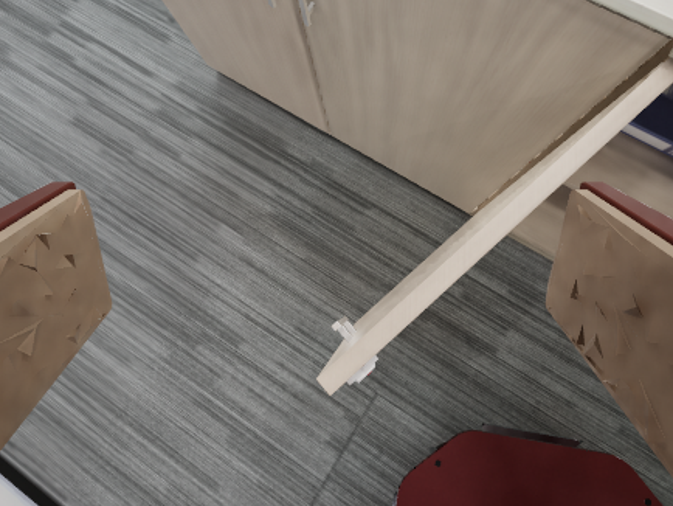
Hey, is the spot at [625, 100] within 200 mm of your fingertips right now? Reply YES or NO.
NO

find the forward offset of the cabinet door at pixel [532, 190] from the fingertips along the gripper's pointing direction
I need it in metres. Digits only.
0.290

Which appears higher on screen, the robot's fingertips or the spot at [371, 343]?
the robot's fingertips

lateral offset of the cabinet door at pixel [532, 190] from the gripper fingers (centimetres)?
17.3 right

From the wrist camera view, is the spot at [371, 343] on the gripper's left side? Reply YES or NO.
NO

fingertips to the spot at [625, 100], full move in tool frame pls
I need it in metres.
0.260 right, then 0.027 down, then 0.329 forward

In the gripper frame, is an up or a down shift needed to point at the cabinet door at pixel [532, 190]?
down

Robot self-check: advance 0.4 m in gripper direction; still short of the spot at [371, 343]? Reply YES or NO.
NO

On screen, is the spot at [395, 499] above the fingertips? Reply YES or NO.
NO

